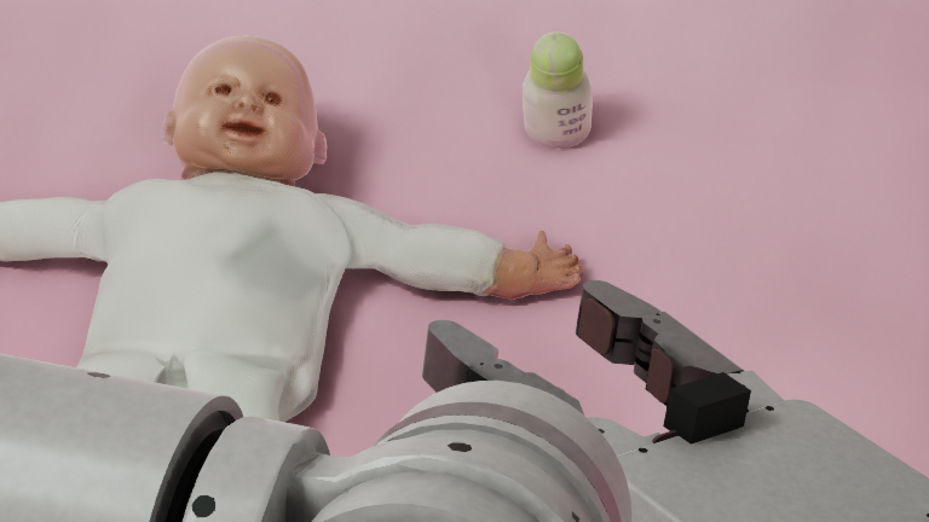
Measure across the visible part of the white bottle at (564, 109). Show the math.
Real span ≈ 5.4 cm
Edges: (524, 109), (591, 109)
Apparent span = 591 − 524 = 67 px
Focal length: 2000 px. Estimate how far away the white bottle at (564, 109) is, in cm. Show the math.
Depth = focal length × real span / apparent span = 2000 × 5.4 / 67 = 161.2 cm
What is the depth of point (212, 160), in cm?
151.4
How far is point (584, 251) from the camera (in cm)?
154.6
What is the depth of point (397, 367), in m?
1.481
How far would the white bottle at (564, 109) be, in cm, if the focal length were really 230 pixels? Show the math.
Depth = focal length × real span / apparent span = 230 × 5.4 / 67 = 18.5 cm
